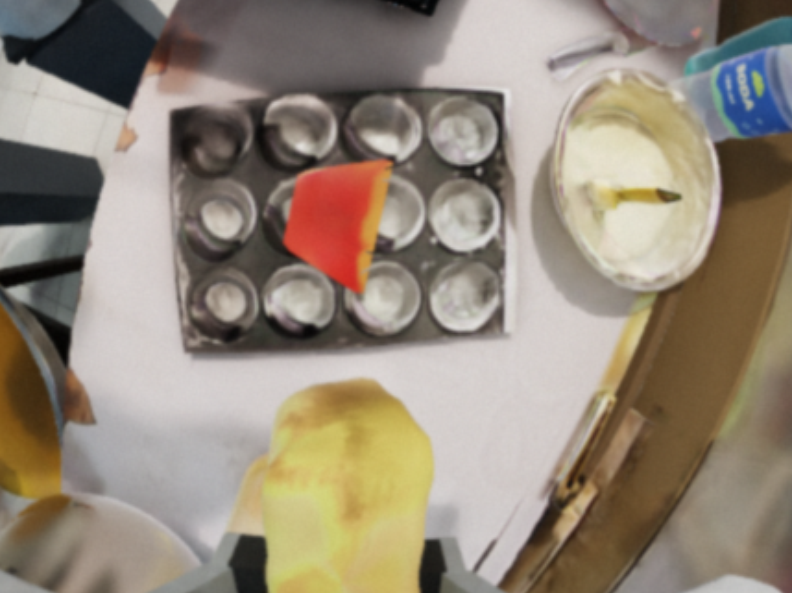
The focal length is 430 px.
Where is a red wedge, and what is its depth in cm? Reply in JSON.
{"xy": [329, 241], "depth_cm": 40.0}
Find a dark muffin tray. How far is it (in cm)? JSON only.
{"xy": [250, 287], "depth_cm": 40.6}
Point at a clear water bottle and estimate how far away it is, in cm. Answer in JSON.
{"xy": [778, 76], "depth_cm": 21.2}
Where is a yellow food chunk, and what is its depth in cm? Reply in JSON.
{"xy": [346, 438], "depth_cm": 8.6}
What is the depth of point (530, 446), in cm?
47.7
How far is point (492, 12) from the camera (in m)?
0.383
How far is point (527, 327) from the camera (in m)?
0.449
